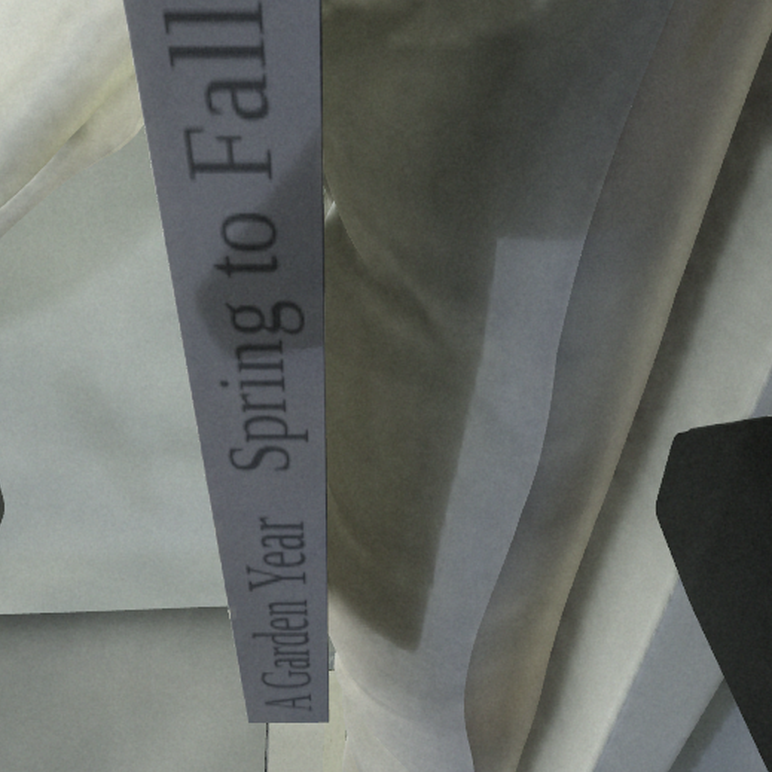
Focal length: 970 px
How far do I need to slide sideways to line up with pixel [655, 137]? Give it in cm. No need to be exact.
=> 4 right
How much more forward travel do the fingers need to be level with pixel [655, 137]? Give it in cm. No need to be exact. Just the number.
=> 3
